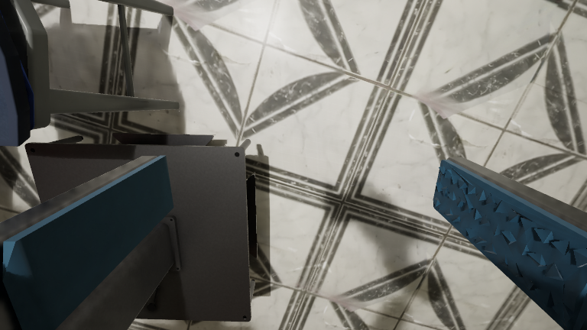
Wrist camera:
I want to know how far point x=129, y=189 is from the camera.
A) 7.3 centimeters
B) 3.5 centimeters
A
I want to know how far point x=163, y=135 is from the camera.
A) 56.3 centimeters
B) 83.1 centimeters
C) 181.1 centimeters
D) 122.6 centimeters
B
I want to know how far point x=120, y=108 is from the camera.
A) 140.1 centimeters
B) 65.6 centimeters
B
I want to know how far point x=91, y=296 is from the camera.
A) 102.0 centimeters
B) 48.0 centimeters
B
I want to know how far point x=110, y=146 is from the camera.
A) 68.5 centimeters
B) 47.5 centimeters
A
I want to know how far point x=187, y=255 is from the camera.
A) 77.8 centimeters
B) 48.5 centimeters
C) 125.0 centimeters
A
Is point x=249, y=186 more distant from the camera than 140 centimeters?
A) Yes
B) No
B
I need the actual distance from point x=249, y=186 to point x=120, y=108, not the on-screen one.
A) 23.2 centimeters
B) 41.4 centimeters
B
